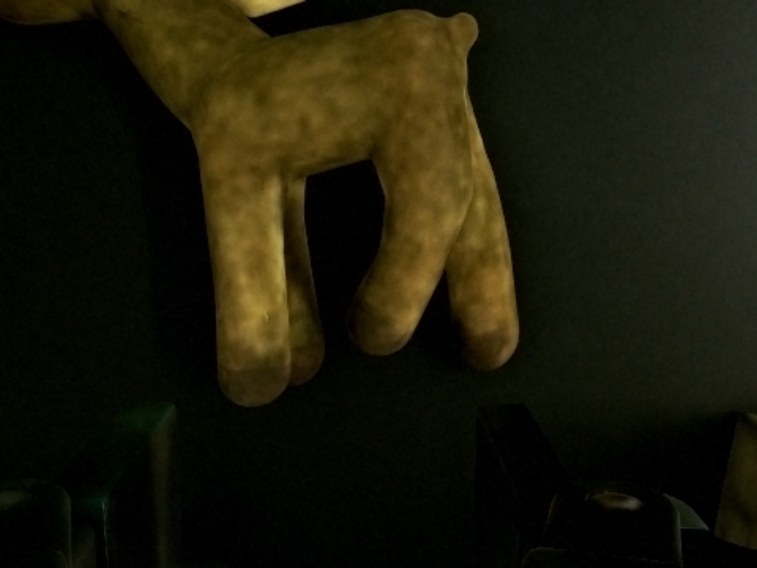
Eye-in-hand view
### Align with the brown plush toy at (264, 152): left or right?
left

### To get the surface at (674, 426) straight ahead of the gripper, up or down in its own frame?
down

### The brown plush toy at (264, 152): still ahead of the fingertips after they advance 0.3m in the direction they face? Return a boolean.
false

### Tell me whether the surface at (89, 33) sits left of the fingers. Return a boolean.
true

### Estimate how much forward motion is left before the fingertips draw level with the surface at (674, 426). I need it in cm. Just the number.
21.9

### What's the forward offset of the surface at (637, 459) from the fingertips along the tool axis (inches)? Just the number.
8.7

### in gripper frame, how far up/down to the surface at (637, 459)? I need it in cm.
down: 7.2

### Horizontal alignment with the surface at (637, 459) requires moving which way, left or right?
right

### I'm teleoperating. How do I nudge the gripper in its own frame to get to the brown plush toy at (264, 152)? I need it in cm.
left: 2.7, up: 4.2, forward: 17.6

